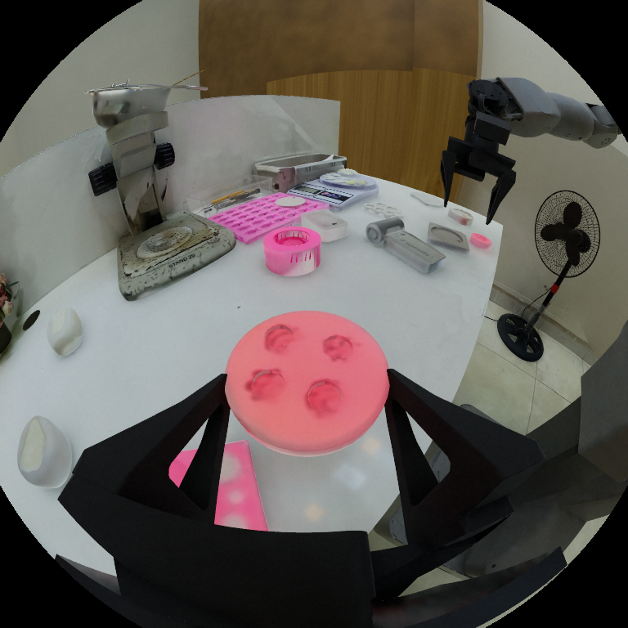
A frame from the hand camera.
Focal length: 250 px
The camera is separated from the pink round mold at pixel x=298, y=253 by 28.2 centimeters.
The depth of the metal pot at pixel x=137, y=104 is 16.5 centimeters.
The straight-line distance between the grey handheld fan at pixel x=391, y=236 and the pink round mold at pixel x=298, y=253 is 15.8 centimeters.
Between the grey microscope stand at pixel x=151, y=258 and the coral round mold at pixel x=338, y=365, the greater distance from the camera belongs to the grey microscope stand.
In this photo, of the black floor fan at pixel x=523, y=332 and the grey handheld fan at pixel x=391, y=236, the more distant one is the black floor fan.
